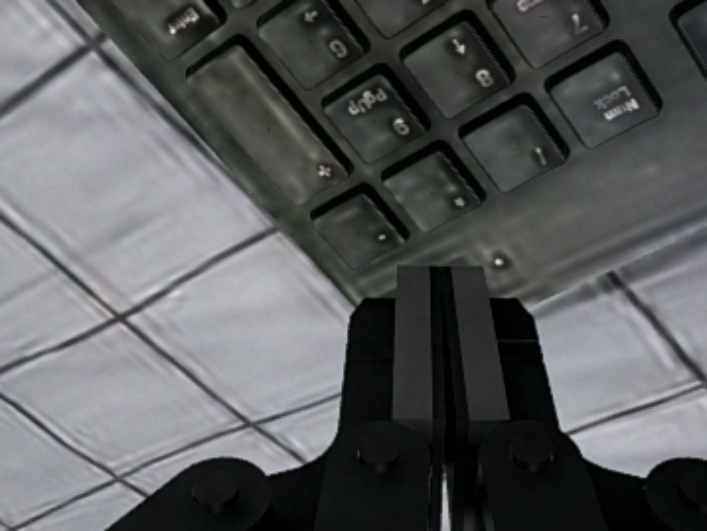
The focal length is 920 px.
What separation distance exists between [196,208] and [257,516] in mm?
130

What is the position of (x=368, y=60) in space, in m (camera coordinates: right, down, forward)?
(0.003, -0.038, 0.168)

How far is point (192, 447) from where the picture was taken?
0.942 feet

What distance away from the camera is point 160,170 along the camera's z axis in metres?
0.215

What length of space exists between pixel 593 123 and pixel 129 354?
0.499 ft

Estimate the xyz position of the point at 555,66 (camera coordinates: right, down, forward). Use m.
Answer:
(0.036, -0.036, 0.162)

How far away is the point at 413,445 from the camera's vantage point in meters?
0.109

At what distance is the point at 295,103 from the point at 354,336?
0.060 m

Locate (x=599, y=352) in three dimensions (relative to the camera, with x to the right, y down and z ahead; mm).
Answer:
(63, 22, 235)

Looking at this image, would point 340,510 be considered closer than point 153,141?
Yes

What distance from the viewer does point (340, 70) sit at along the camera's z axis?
168 millimetres

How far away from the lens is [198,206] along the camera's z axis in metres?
0.221

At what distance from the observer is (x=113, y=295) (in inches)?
9.67

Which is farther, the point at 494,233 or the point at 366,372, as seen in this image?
the point at 494,233

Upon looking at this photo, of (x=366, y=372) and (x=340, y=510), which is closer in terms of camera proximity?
(x=340, y=510)

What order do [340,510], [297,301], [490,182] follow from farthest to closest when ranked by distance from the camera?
1. [297,301]
2. [490,182]
3. [340,510]

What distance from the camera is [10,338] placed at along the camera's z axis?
263 millimetres

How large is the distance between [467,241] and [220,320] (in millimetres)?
85

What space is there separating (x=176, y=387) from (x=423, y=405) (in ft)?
0.541

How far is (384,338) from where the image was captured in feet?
0.438

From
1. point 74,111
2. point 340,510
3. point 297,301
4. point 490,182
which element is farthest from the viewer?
point 297,301

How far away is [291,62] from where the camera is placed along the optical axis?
16.9 cm

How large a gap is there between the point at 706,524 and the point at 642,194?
0.089 meters
